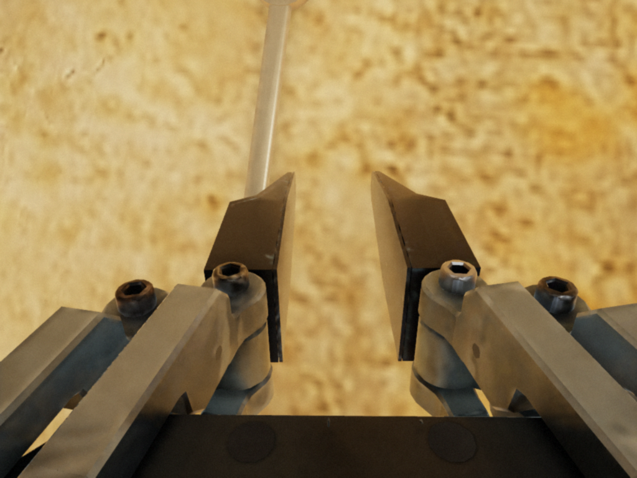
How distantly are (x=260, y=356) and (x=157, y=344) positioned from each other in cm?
2.6

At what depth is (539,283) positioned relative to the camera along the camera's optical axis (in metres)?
0.067

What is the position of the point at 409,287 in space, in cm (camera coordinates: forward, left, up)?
(8.0, -1.5, -0.8)

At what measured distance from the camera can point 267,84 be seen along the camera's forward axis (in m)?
0.166

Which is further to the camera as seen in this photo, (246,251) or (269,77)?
(269,77)

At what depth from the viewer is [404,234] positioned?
8.7 cm

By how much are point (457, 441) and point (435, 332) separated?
0.083 feet

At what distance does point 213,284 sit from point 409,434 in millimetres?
37

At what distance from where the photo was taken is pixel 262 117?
16.5cm

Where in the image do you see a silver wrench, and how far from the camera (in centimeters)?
(277, 66), 16.6 centimeters

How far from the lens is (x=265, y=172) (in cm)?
16.4

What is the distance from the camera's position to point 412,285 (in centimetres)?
8.0

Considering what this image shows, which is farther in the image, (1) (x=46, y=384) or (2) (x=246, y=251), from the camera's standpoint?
(2) (x=246, y=251)

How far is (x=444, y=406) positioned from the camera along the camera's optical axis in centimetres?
7.3

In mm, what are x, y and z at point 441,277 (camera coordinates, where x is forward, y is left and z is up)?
(70, -18, -6)

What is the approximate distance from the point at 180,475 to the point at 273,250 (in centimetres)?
4.4

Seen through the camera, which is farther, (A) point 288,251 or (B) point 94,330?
(A) point 288,251

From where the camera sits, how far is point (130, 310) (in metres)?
0.065
